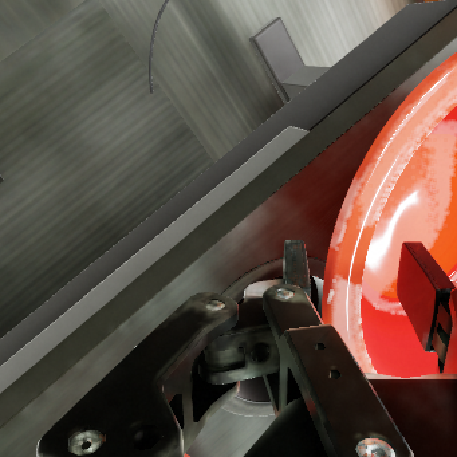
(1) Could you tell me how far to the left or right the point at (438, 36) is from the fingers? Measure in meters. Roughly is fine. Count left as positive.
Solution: -0.05
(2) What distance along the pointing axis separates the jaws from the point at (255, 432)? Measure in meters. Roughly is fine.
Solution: 0.02
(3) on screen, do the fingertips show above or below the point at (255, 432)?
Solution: above
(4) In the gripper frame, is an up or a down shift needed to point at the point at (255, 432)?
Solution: down
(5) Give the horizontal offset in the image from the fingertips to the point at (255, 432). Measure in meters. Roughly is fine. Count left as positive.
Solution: 0.04
